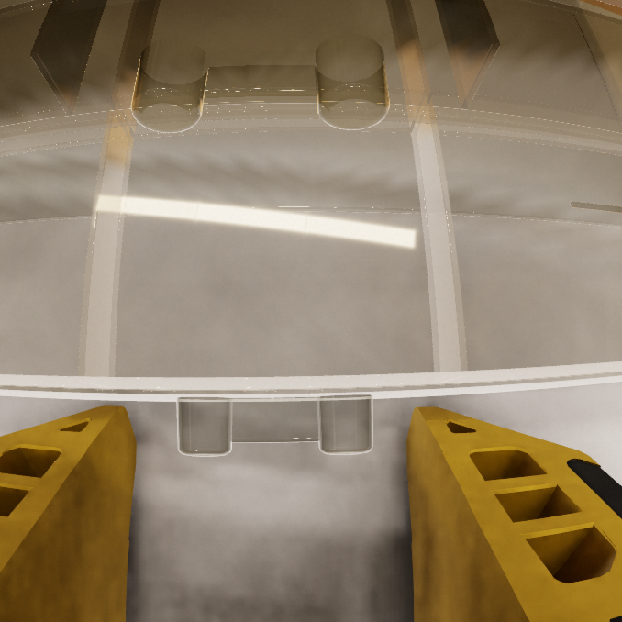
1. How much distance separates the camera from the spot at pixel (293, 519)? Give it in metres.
Around 0.096 metres
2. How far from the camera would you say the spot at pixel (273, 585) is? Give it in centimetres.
Around 9.2 centimetres
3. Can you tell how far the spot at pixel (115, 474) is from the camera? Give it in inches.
Around 3.3 inches
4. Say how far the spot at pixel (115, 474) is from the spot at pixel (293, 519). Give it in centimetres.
Around 3.8 centimetres
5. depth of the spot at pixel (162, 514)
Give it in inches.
Around 3.7 inches
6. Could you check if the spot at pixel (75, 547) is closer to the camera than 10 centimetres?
Yes
